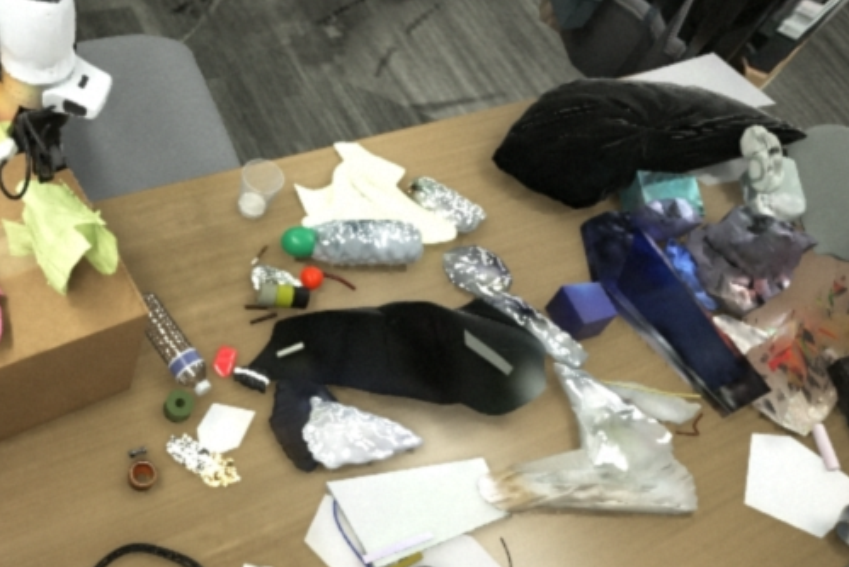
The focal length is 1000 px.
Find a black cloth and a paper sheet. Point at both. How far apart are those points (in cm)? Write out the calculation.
Black cloth: pixel (346, 343), depth ≈ 190.1 cm
Paper sheet: pixel (451, 564), depth ≈ 176.1 cm
Difference in the image plane ≈ 41.7 cm
Depth difference = 190.1 − 176.1 = 14.0 cm
Straight-line distance = √(difference in the image plane² + depth difference²) = √(41.7² + 14.0²) = 44.0 cm
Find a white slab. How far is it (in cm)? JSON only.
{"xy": [433, 501], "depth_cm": 180.5}
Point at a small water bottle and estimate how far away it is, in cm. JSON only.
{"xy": [177, 346], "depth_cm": 178.3}
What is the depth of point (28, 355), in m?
1.478
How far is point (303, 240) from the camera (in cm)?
197.6
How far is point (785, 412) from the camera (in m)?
2.130
